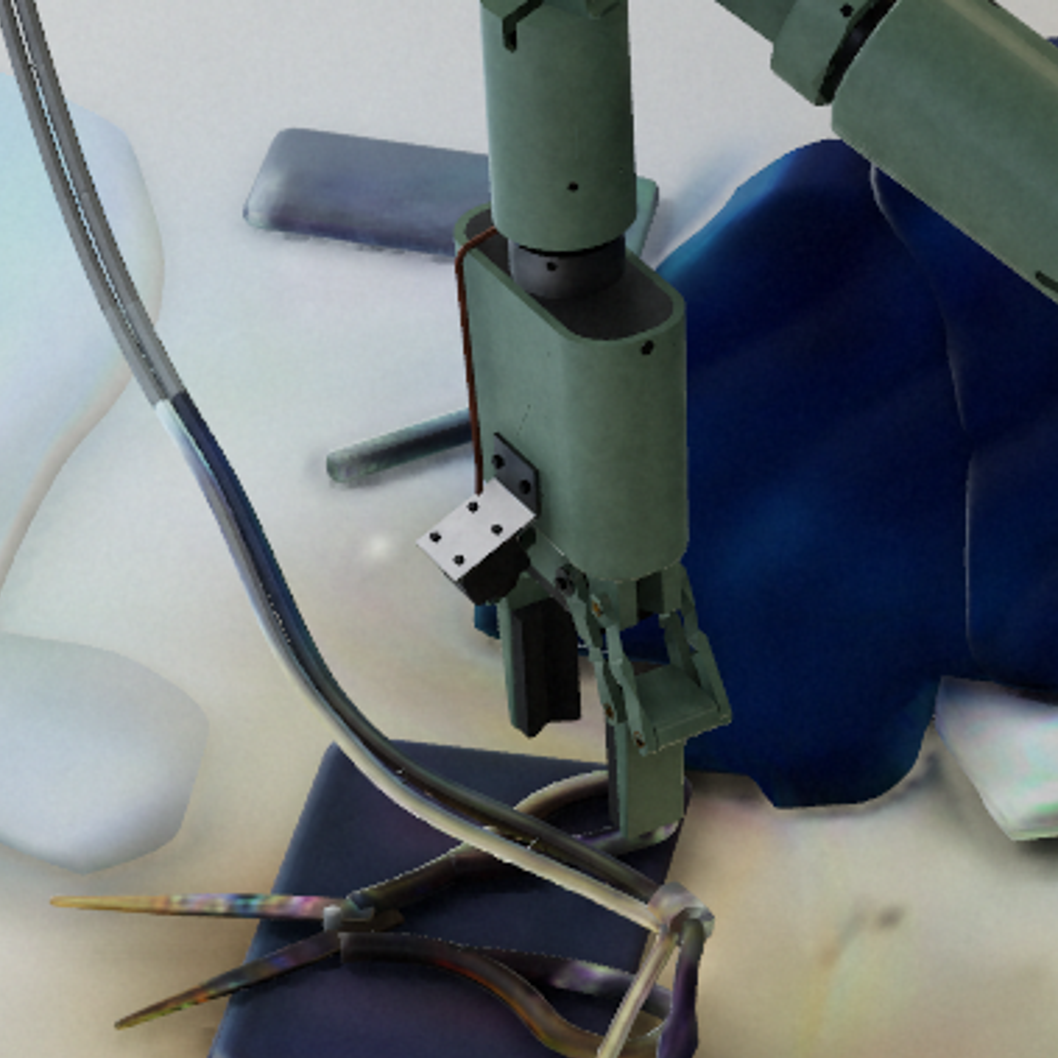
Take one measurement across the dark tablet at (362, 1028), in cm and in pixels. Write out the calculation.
Real size ≈ 11.4 cm
Endpoints: (223, 1011), (560, 1053)
Size in the image = √((560 − 223)² + (1053 − 1011)²) = 340 px
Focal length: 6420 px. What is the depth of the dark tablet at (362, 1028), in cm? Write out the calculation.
Depth = focal length × real size / size in the image = 6420 × 11.4 / 340 = 215.3 cm
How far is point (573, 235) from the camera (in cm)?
203.4
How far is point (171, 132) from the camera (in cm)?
261.3
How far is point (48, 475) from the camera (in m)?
2.399
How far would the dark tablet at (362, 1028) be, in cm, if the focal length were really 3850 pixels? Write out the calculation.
Depth = focal length × real size / size in the image = 3850 × 11.4 / 340 = 129.1 cm
